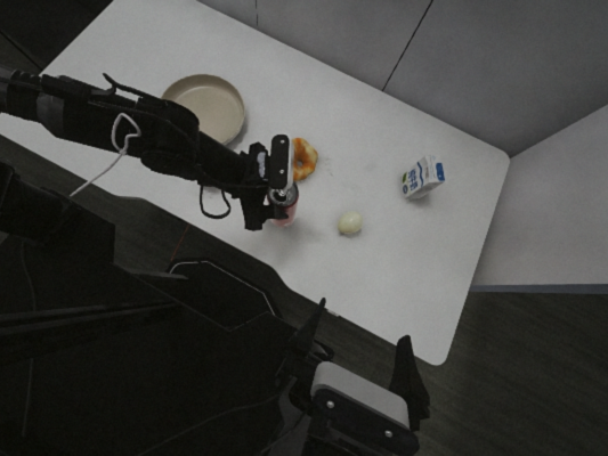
the point at column 183, row 97 distance from viewpoint (cm): 64.4
camera depth of the point at column 501, row 162 (cm): 69.4
the point at column 127, row 11 depth value (cm): 69.7
Euclidean the point at column 183, row 97–the point at column 501, row 162 (cm): 86.4
